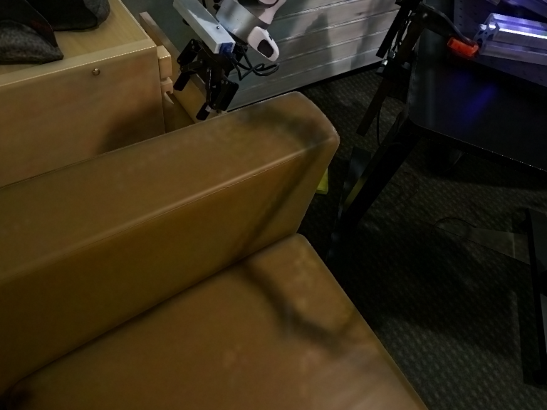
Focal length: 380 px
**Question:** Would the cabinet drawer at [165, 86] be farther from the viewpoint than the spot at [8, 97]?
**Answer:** Yes

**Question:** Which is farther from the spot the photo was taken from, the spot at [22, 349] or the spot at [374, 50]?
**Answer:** spot at [374, 50]

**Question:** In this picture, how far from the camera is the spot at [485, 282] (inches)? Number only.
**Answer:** 49.3

